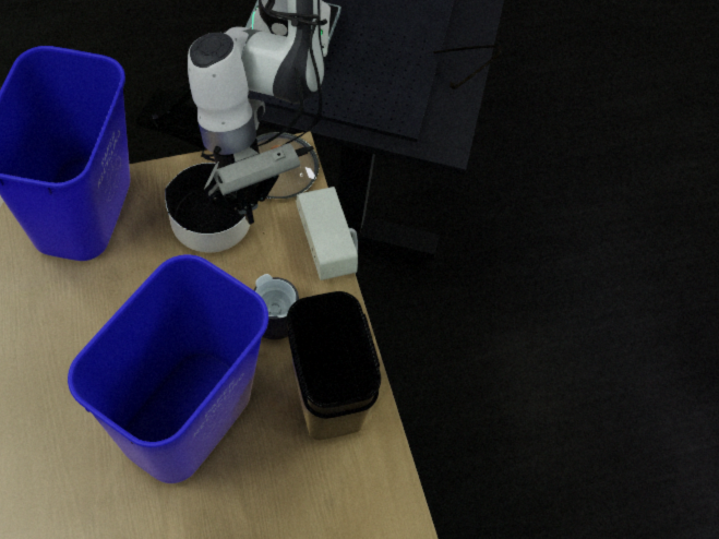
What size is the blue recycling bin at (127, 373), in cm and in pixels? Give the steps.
True size ≈ 30.4 cm
Opposite edges: (113, 440), (242, 283)
Apparent size = sqrt((242 - 113)^2 + (440 - 283)^2) = 203 px
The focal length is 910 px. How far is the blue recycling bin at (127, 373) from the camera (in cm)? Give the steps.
Distance = focal length * true size / apparent size = 910 * 30.4 / 203 = 136.3 cm
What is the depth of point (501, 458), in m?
2.36
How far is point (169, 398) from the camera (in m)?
1.62
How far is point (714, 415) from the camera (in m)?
2.46
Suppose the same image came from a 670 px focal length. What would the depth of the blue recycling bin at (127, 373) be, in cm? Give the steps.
Distance = focal length * true size / apparent size = 670 * 30.4 / 203 = 100.3 cm
